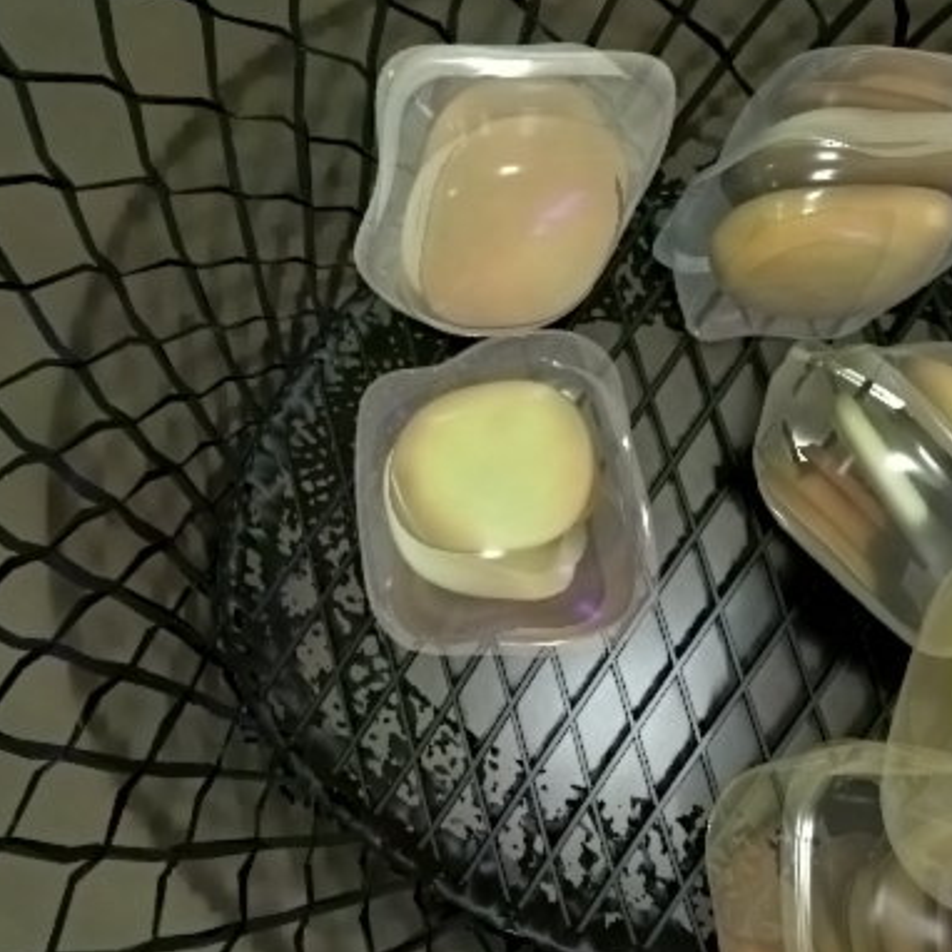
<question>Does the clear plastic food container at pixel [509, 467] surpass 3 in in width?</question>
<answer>No</answer>
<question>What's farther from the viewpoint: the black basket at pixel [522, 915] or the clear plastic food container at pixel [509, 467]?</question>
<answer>The black basket</answer>
